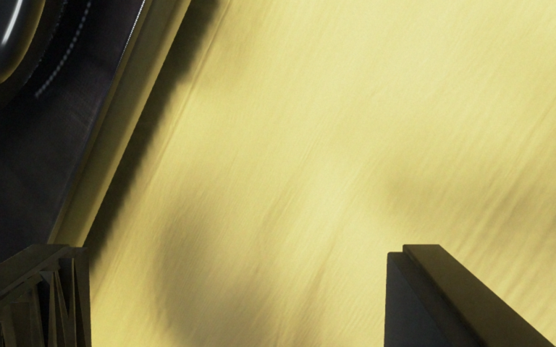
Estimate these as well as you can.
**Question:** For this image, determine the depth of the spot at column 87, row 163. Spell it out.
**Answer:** Twenty-seven centimetres

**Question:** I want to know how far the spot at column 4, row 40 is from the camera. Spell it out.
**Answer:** Sixteen centimetres

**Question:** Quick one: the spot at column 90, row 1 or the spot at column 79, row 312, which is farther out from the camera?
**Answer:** The spot at column 90, row 1

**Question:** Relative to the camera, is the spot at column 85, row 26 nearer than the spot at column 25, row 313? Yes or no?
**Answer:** No

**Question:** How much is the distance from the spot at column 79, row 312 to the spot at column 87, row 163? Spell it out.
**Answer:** Twenty centimetres

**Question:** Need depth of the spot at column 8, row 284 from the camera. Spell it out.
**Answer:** Seven centimetres

